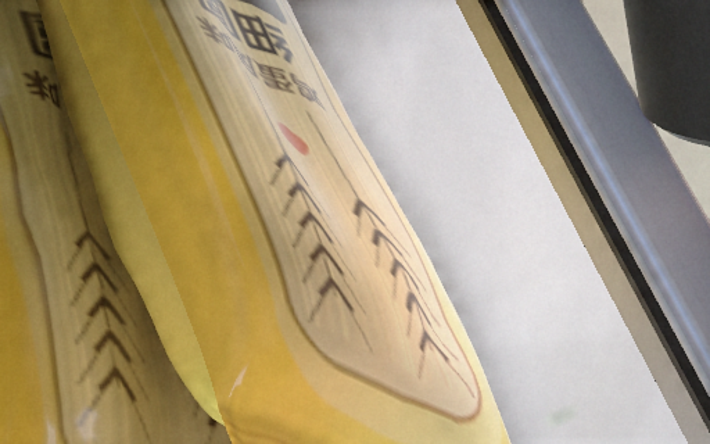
**Question:** Hey, which is nearer the camera, the spot at (x=192, y=315) or the spot at (x=624, y=92)?
**Answer:** The spot at (x=192, y=315).

**Question:** How far is the spot at (x=21, y=111) from me, looking through this camera?
**Answer:** About 45.1 centimetres.

**Question:** Along the viewing direction, how far away is the spot at (x=74, y=186)?
**Answer:** About 44.7 centimetres.

**Question:** So how far away from us is the spot at (x=556, y=339) in this picture?
**Answer:** About 46.6 centimetres.

**Question:** Compute the depth of the spot at (x=290, y=206) in camera coordinates.
**Answer:** About 42.8 centimetres.

**Question:** The spot at (x=290, y=206) and the spot at (x=465, y=323): distance?
**Answer:** About 6.5 centimetres.

